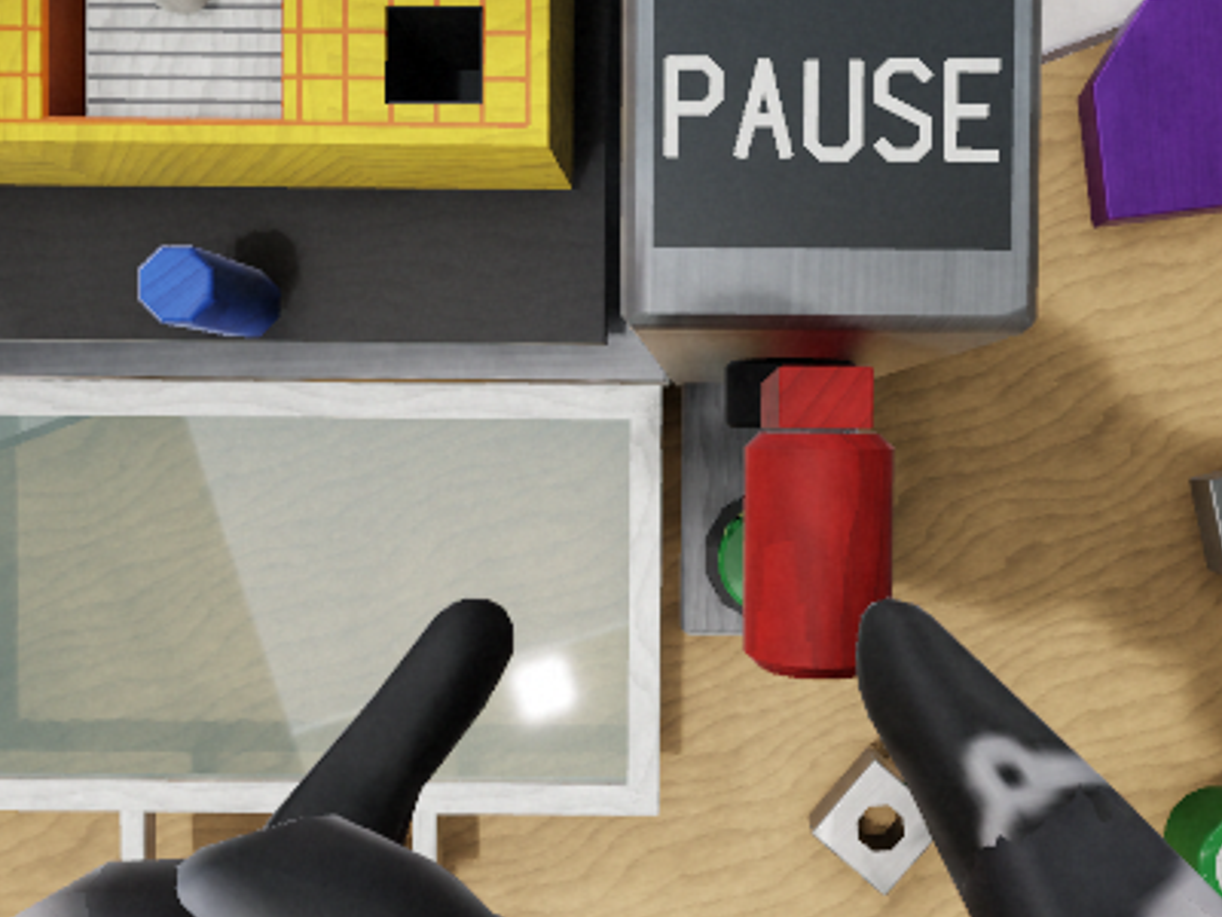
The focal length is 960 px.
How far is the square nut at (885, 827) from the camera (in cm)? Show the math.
Real span ~ 3.0 cm
Edges: (834, 784), (919, 856)
Apparent span = sqrt((919 - 834)**2 + (856 - 784)**2) = 111 px
Depth = focal length * real span / apparent span = 960 * 3.0 / 111 = 25.9 cm
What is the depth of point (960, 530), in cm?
27.9
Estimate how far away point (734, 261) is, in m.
0.118
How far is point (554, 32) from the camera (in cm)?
20.3
